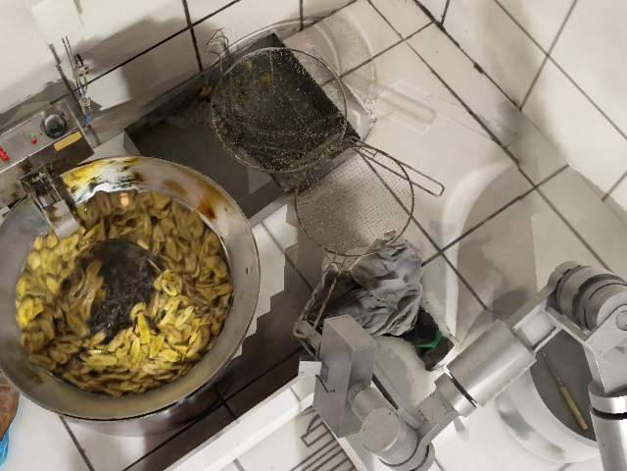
The depth of the point at (96, 154) minus the depth of the large pan at (236, 326) comes out to 0.35 metres.
The segment joining the point at (16, 304) and the point at (165, 227) has a length of 0.36 metres.
The camera is separated from the banana chip at (96, 356) by 1.63 metres.
The steel fryer control box at (44, 144) sits 1.60 metres from the camera.
The distance between the lens and the point at (165, 227) is 1.74 metres.
